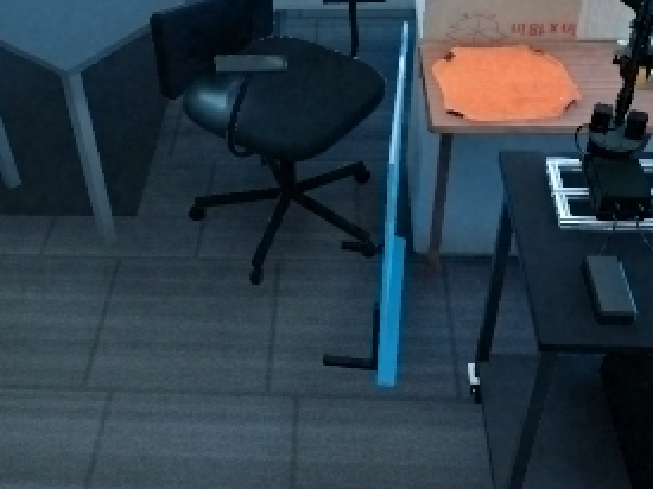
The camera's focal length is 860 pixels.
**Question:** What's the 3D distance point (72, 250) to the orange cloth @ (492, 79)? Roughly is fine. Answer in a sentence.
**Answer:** I get 1.4 metres.

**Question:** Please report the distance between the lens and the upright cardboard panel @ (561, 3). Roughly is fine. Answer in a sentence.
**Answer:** It's 2.1 metres away.

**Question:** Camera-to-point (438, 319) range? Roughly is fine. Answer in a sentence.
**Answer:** That's 2.5 metres.

